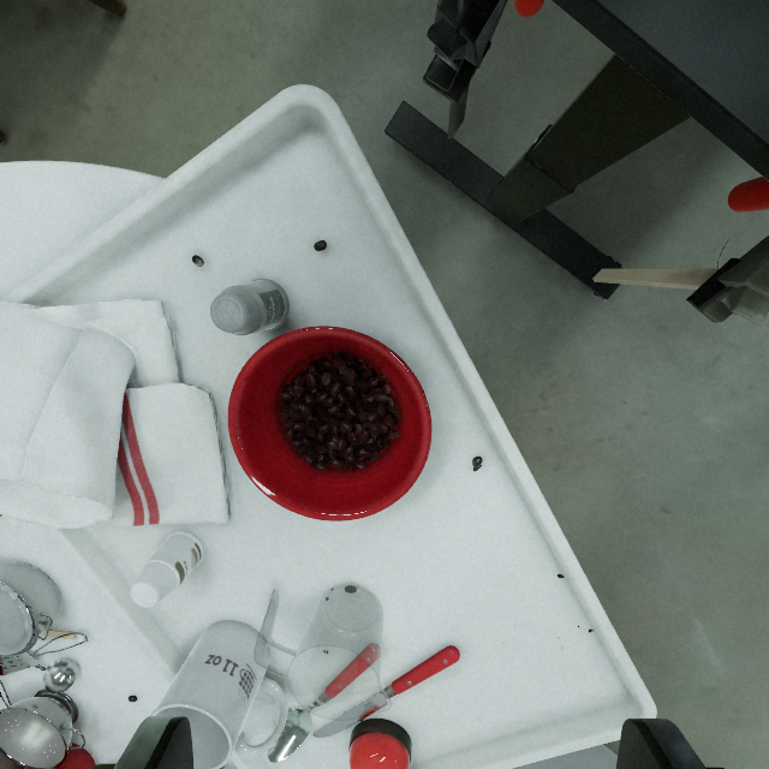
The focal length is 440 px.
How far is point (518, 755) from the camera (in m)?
0.452
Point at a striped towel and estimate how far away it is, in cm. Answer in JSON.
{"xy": [159, 472], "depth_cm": 41.0}
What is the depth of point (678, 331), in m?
1.033
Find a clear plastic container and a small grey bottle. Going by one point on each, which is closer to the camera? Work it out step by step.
Clear plastic container: pixel (334, 635), depth ≈ 37.2 cm
Small grey bottle: pixel (257, 313), depth ≈ 32.2 cm
Compare the depths: 32.2 < 37.2
Answer: small grey bottle
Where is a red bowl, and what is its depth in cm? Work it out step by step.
Position in the image: (255, 398)
Opposite edges: (257, 350), (402, 496)
Size in the image = √((402 - 257)² + (496 - 350)²) = 206 px
True size ≈ 16.2 cm
Depth = focal length · true size / size in the image = 440 · 16.2 / 206 = 34.6 cm
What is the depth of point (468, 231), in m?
1.026
